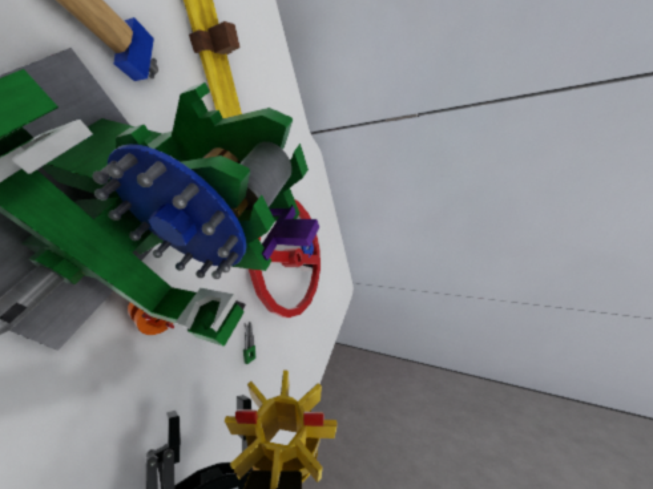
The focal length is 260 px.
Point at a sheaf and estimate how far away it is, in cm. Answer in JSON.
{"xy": [208, 36], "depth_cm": 22.2}
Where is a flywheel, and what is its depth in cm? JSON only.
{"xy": [299, 258], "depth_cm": 38.0}
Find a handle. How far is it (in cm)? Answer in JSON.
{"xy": [116, 31], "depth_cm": 16.1}
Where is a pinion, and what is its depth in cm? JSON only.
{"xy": [317, 428], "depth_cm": 8.5}
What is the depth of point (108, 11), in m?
0.155
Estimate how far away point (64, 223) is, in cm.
11.7
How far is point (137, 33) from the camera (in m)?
0.174
